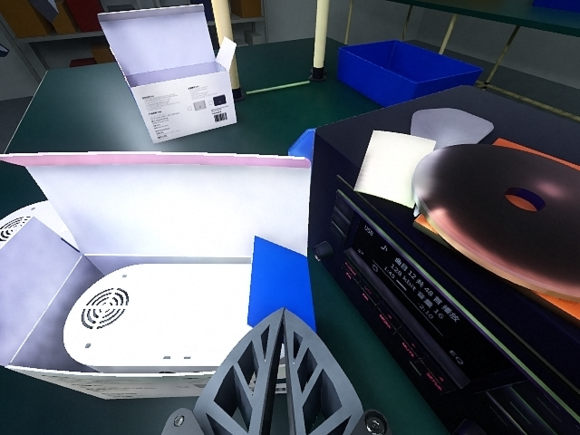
Could you work out the distance between the white paper sheet at pixel (388, 178) and the spot at pixel (541, 133), in millimeters? Just about 155 mm.
Which of these is closer to the viewer: the white paper sheet at pixel (388, 178) or the open box at pixel (178, 37)? The white paper sheet is nearer.
Checking: how far is the dark round disc at pixel (474, 198) from my camera right now, in millimeters? It's 130 mm away.
depth check: the spot at pixel (178, 243) vs the spot at pixel (442, 271), which is farther The spot at pixel (178, 243) is more distant.
